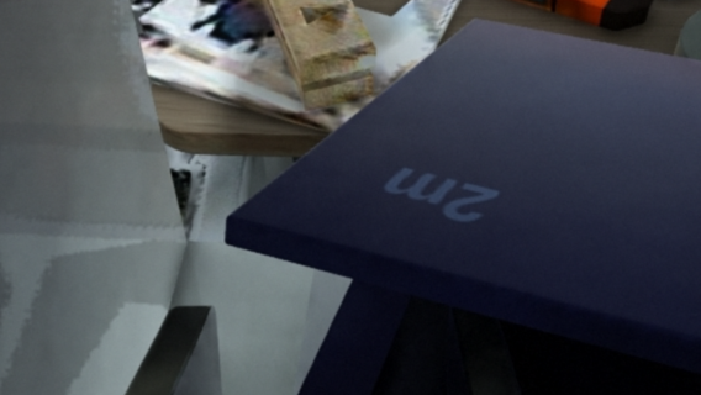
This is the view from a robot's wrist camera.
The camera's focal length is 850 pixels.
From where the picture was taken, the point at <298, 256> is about 90 mm away.
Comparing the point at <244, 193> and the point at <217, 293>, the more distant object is the point at <244, 193>.
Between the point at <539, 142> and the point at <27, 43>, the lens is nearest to the point at <539, 142>.
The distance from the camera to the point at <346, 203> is 99 mm.
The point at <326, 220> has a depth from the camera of 94 mm.
